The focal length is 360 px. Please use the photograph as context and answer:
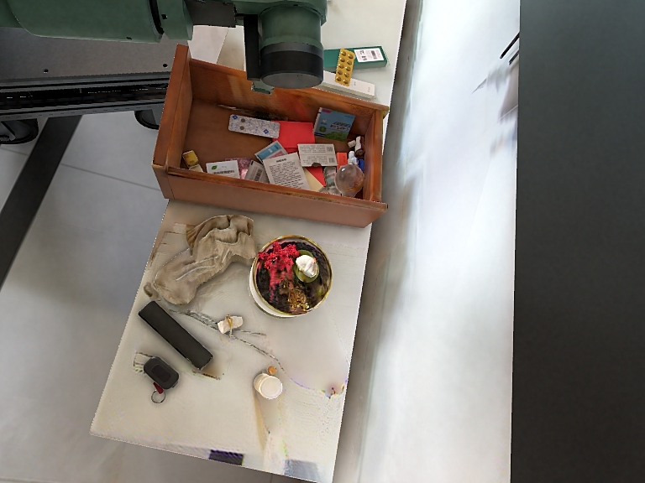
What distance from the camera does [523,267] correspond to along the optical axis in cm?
39.5

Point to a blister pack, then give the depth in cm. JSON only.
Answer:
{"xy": [245, 123], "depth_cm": 77.4}

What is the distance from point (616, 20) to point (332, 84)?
1.964 ft

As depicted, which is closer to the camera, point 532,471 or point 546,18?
point 532,471

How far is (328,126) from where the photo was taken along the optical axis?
0.80 meters

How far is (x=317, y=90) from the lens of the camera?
728 millimetres

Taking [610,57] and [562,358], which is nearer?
[562,358]

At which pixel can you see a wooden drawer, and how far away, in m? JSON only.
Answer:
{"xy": [208, 141], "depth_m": 0.748}

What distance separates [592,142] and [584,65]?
9.8 centimetres

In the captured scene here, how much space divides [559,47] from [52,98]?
977 mm

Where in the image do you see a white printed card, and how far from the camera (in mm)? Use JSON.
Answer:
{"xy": [310, 154], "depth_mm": 783}

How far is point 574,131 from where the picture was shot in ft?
1.23

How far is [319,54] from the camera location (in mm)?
306

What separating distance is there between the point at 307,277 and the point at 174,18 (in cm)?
42.0

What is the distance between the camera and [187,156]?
71.3 centimetres

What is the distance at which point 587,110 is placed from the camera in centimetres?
36.6

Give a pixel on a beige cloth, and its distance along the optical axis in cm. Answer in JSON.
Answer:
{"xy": [189, 265], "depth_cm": 67.8}

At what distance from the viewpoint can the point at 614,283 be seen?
0.30 m

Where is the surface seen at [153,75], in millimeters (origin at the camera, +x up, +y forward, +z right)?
(371, 803, -377)

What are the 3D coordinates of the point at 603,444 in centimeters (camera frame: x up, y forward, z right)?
(-15.5, 27.5, 21.4)

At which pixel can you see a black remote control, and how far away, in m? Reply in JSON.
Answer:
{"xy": [192, 354], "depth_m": 0.647}

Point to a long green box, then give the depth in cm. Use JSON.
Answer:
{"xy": [363, 57], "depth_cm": 91.9}

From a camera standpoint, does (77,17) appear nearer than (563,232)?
Yes
